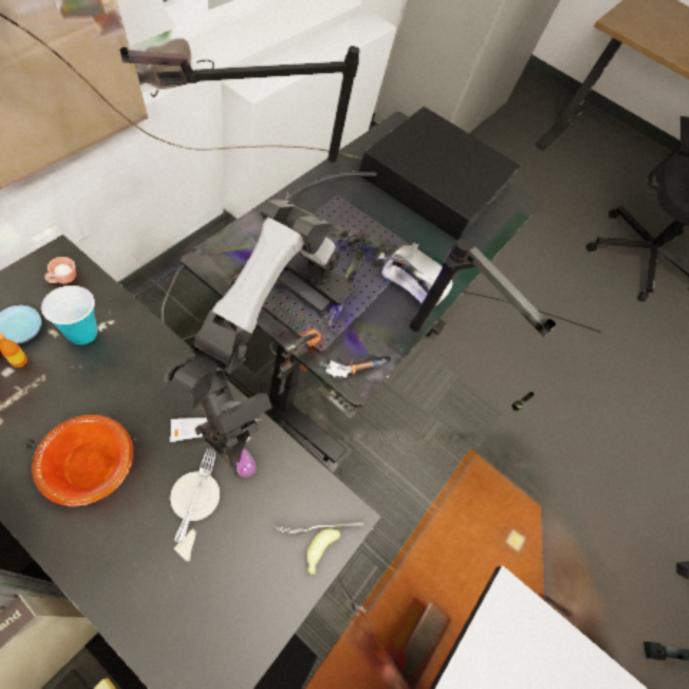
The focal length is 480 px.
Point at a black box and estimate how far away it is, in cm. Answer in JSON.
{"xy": [429, 167], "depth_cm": 146.3}
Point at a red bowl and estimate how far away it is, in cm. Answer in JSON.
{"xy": [66, 478], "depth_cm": 95.7}
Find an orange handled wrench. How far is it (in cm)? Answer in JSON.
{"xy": [336, 373], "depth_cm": 114.9}
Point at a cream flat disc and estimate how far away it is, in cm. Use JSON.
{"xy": [187, 485], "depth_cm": 98.8}
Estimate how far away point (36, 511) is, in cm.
92.1
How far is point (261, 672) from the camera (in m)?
0.855
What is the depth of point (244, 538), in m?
0.959
